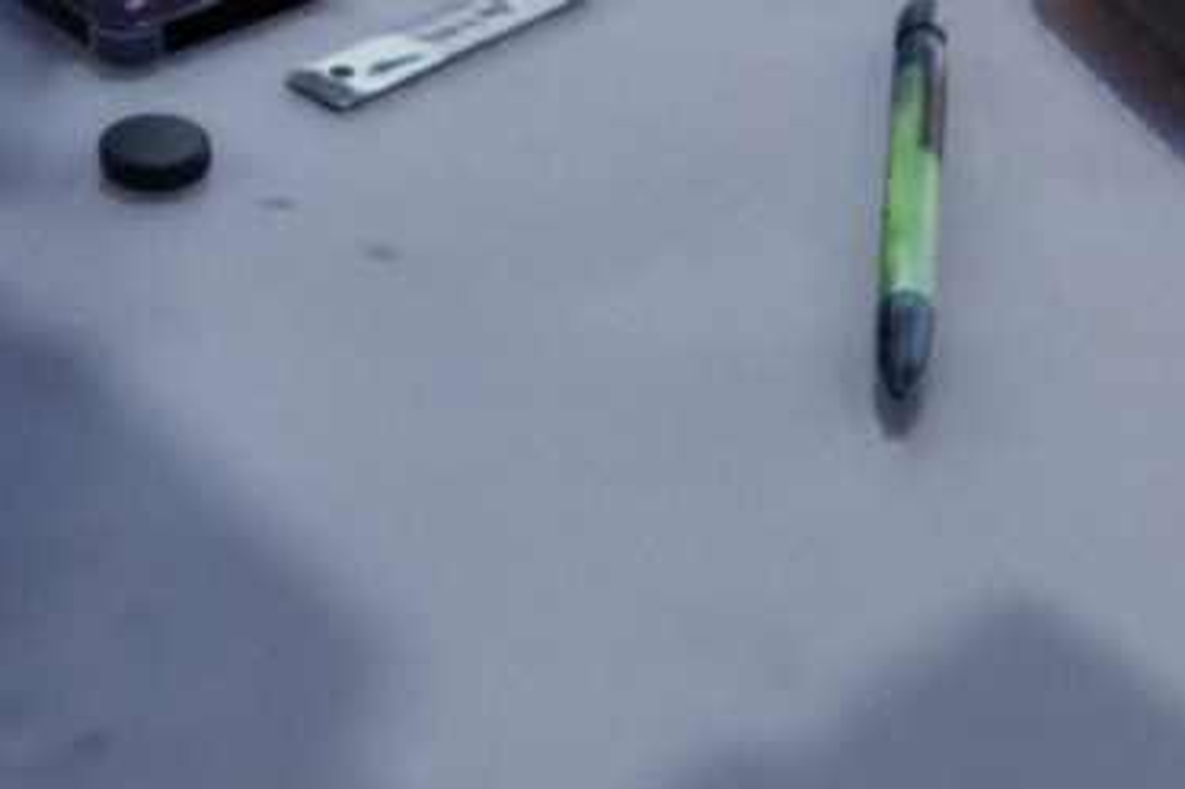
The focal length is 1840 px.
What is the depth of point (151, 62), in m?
0.42
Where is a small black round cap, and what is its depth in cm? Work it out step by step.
Location: (151, 148)
Endpoints: (99, 154), (210, 154)
Size in the image = 210 - 99 = 111 px
Actual size ≈ 2.3 cm
Distance from the camera = focal length · actual size / size in the image = 1840 · 2.3 / 111 = 38.1 cm
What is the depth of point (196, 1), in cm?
42.7
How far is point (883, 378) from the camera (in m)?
0.34
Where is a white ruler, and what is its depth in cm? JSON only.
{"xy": [439, 36], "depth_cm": 43.6}
